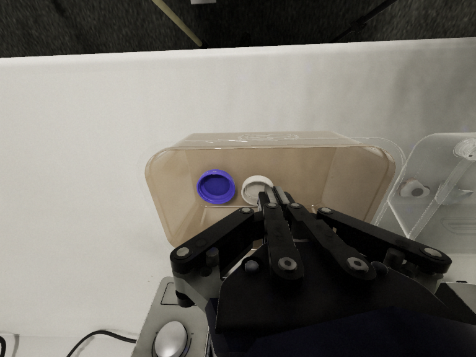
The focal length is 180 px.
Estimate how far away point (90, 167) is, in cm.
18.6
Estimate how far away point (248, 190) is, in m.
0.173
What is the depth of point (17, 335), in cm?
45.7
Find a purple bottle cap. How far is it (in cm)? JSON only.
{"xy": [209, 188], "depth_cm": 19.0}
